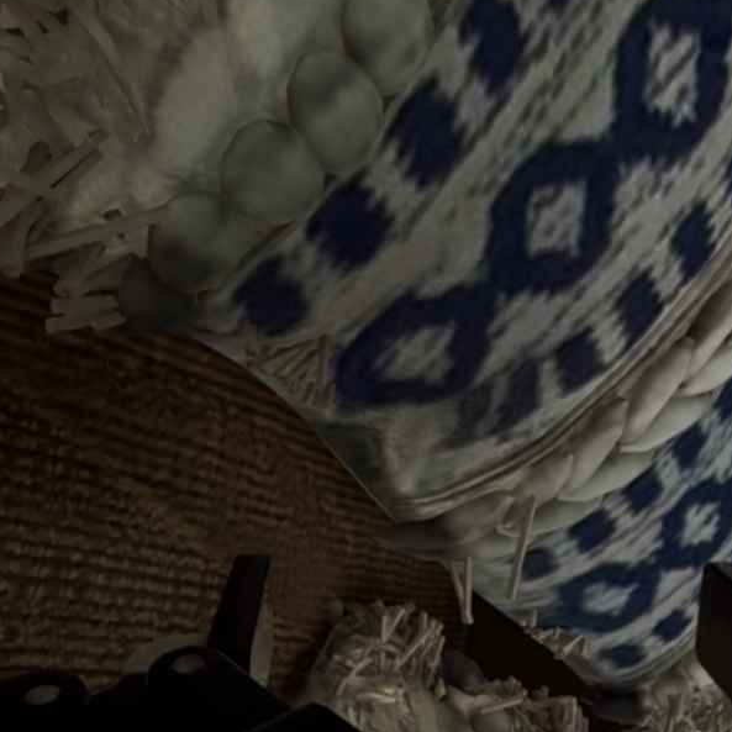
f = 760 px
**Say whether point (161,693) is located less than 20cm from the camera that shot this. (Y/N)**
Y

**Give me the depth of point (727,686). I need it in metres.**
That's 0.143m.

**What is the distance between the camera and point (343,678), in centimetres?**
It's about 22.0cm away.

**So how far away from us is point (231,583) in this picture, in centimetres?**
About 13.6cm.

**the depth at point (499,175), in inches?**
Estimated at 5.9in.

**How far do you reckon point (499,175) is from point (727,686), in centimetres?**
I get 10.5cm.

